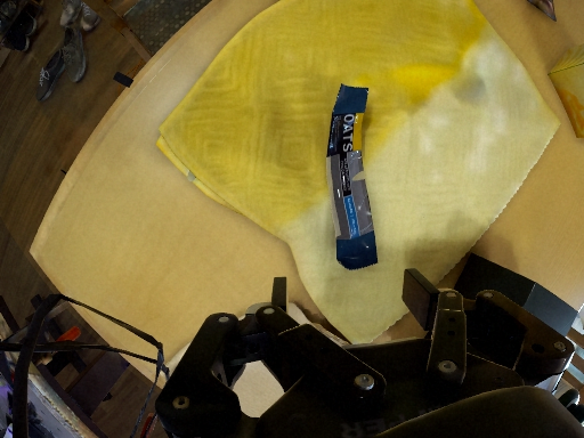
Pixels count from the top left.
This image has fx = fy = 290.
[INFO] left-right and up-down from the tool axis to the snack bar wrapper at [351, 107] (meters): right 0.017, then up 0.117
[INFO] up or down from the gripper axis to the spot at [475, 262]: down
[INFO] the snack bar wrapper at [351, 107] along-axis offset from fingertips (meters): 0.075
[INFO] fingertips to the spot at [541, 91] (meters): 0.392
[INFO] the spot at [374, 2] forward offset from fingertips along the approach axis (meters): 0.119
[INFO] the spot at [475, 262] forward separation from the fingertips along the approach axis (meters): 0.102
